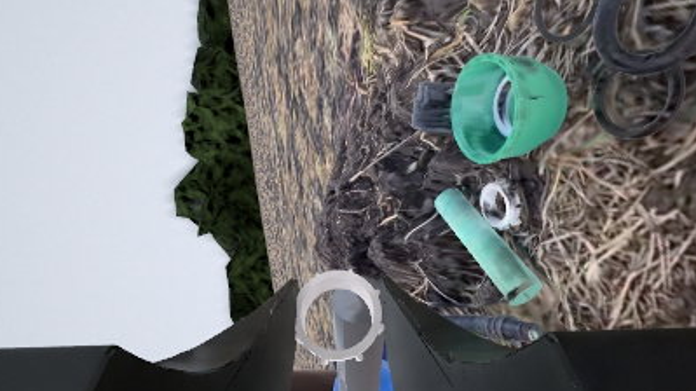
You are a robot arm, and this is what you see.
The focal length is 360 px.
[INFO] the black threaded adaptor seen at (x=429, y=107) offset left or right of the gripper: Right by 7.1 cm.
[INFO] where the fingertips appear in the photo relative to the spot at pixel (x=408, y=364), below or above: Above.
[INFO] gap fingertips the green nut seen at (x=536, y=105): 15.2 cm.
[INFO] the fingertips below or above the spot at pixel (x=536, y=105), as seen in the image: Below.
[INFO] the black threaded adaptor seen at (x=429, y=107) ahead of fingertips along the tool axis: 16.3 cm.
